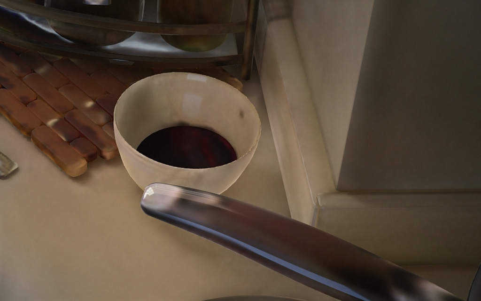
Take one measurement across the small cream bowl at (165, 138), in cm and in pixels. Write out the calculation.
Real size: about 9.4 cm
Edge pixels: (114, 128), (260, 136)
Size in pixels = sqrt((260 - 114)^2 + (136 - 128)^2) = 146 px
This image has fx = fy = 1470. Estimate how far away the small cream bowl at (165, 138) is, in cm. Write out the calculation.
Depth = focal length * real size / size in pixels = 1470 * 9.4 / 146 = 94.6 cm
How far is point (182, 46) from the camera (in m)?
1.054
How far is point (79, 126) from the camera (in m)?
0.997
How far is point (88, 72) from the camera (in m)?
1.043
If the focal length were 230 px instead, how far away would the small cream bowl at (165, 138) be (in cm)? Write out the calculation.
Depth = focal length * real size / size in pixels = 230 * 9.4 / 146 = 14.8 cm
